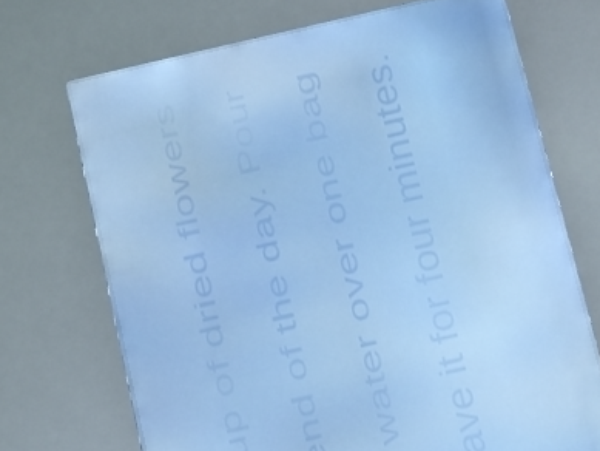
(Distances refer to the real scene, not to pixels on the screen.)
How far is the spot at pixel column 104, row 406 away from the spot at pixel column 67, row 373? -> About 0.4in.
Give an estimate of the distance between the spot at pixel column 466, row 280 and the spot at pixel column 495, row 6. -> About 1.6in apart.
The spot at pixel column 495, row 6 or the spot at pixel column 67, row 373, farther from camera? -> I think the spot at pixel column 67, row 373.
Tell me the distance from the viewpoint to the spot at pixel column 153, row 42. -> The spot at pixel column 153, row 42 sits about 12.3in away.
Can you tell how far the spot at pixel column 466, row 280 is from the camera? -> It's roughly 8.6in from the lens.
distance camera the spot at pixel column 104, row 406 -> I'd estimate 11.7in.
